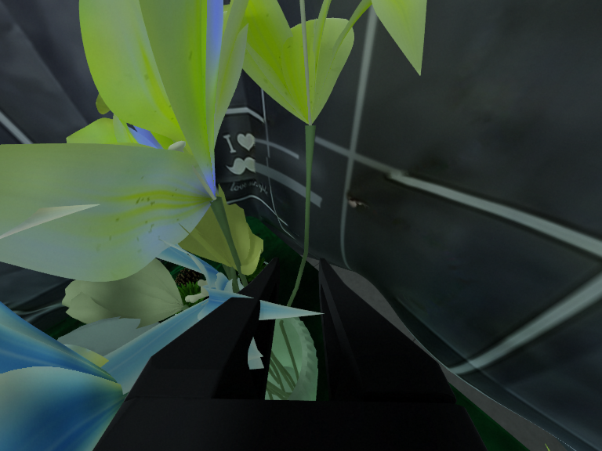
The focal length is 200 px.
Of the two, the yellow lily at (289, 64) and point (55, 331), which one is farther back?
Point (55, 331)
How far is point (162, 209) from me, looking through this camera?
74 mm
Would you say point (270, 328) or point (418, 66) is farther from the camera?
Point (270, 328)
